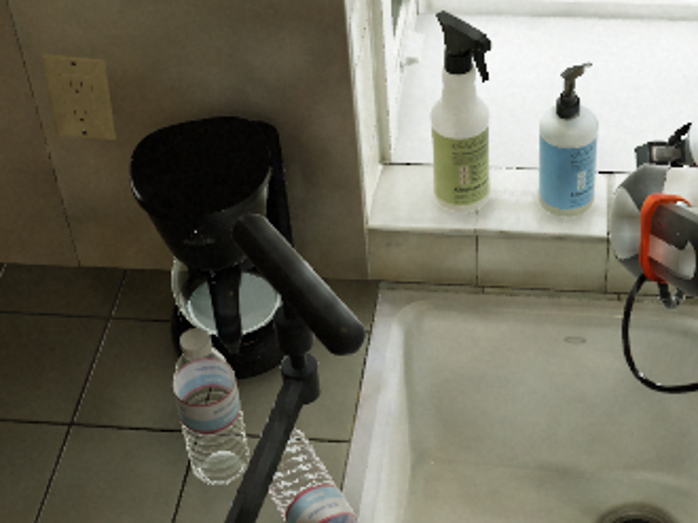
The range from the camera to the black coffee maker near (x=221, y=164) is 1.56 m.
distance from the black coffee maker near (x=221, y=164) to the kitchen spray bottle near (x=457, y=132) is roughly 0.27 m
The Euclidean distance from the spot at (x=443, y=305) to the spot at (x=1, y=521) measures 0.55 m.
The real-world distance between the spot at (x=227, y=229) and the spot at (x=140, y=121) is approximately 0.21 m.
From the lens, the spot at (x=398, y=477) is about 1.76 m away.
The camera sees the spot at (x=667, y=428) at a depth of 1.81 m.
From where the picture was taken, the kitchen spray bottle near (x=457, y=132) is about 1.64 m away.
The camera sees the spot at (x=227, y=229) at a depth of 1.53 m.
